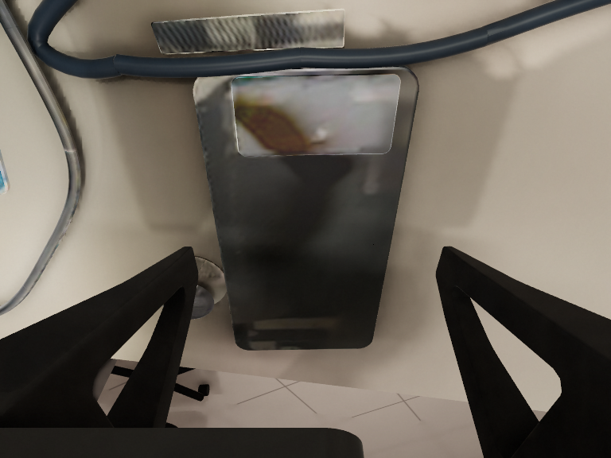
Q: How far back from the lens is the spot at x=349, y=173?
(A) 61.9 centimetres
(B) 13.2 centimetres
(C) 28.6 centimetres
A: B
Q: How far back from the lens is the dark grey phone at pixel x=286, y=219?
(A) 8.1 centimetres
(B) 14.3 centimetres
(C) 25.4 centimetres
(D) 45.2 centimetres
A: B
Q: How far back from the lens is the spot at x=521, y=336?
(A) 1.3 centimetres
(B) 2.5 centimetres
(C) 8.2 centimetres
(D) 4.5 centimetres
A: C
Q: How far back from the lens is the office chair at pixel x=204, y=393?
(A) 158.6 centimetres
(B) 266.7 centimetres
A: A
